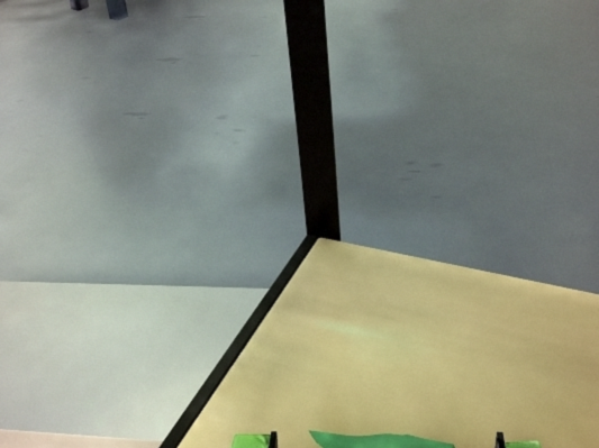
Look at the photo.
The up/down move of the end effector in its own frame that lines it up with point 534,325 is 0.1 inches up.
With respect to the fingers, point 534,325 is located on the right.
The lateral correction needed for point 587,321 is to the right.
